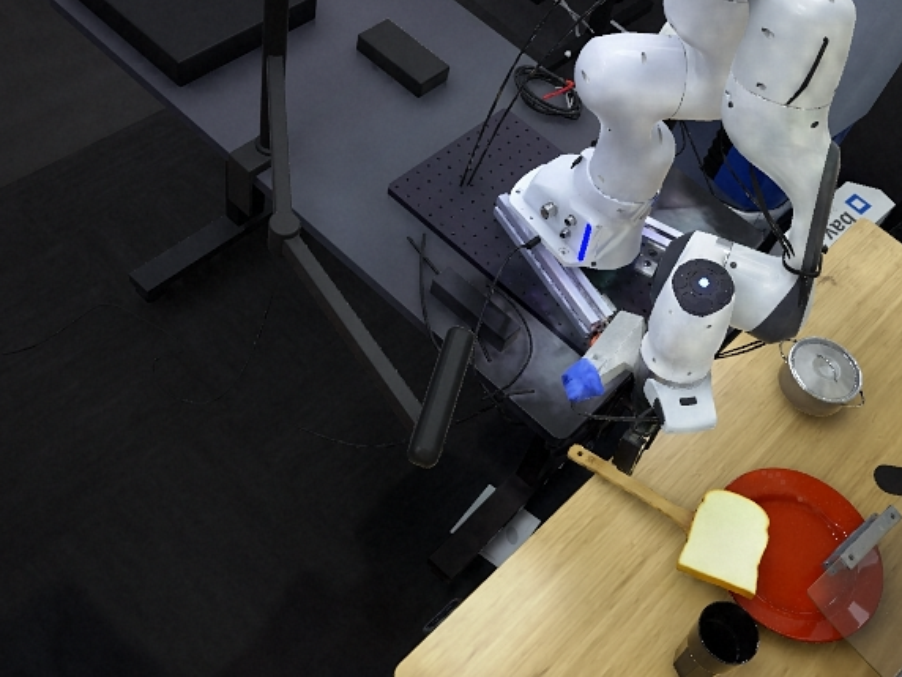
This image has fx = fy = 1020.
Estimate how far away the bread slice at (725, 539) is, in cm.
137.3
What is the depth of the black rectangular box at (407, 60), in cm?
185.9
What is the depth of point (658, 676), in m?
1.313
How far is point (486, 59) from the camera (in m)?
1.921
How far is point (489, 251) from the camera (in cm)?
163.2
